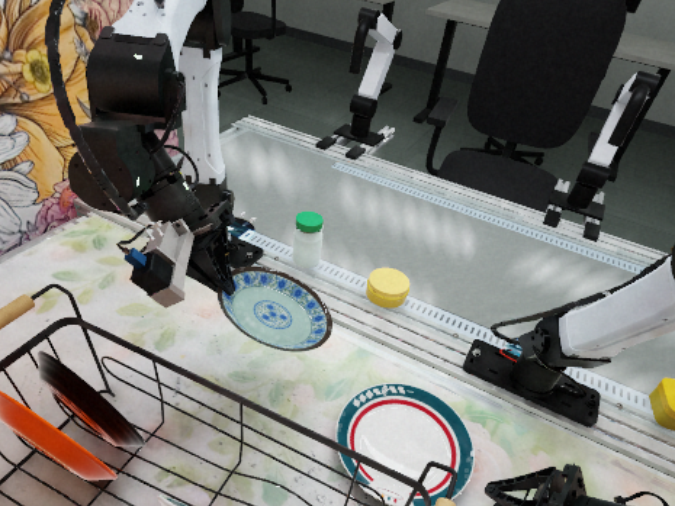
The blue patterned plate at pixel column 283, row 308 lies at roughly 595 millimetres from the camera.
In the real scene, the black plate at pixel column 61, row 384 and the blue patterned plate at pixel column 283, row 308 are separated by 264 millimetres, point to point.
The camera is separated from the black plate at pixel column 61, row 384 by 433 millimetres.
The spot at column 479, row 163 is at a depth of 2005 millimetres.
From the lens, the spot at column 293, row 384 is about 634 millimetres away.
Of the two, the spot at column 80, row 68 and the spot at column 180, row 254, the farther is the spot at column 80, row 68.
